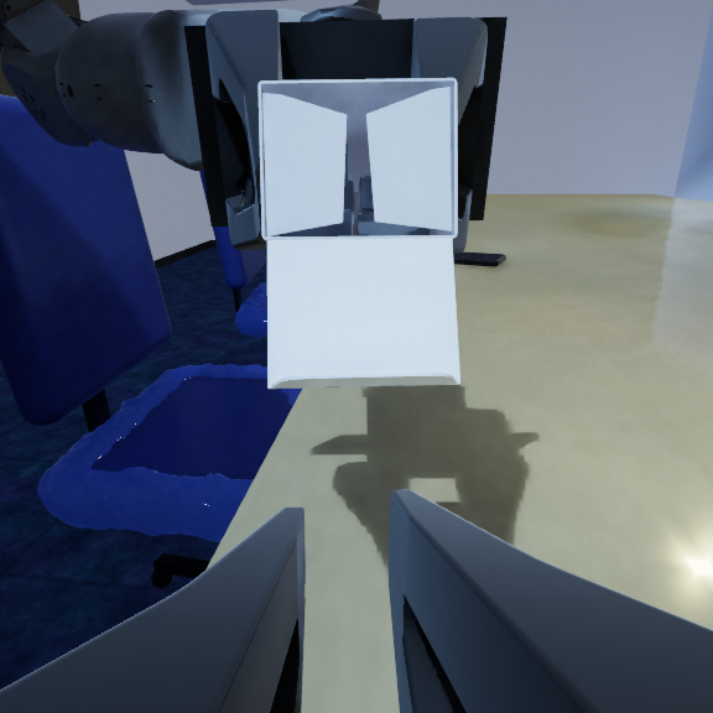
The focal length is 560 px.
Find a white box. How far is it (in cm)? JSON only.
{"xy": [397, 315], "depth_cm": 8.5}
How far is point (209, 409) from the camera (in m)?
1.07
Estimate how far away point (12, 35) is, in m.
0.53
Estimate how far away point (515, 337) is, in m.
0.51
